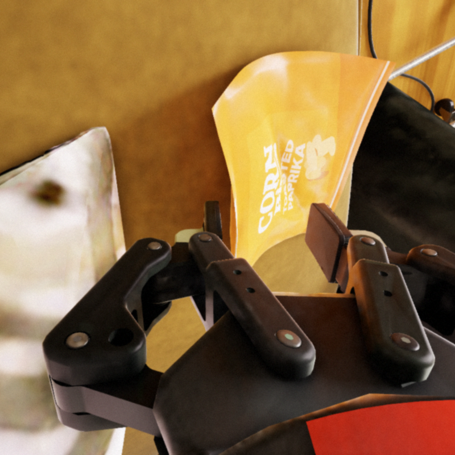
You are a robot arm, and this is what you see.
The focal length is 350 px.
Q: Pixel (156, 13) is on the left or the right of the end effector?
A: left
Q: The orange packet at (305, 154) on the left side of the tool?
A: No
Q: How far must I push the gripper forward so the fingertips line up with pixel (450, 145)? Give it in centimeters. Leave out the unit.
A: 21.2
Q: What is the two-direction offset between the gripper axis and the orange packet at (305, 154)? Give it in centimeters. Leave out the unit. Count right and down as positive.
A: [3.2, -2.1]
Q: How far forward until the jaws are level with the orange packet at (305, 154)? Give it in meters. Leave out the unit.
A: 0.046
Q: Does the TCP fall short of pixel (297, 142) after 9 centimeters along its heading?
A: No
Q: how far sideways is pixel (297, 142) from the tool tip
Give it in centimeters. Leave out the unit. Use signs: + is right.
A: 2.5
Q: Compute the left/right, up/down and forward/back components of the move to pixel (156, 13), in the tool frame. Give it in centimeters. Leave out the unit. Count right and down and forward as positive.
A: [-4.9, -8.9, 0.5]
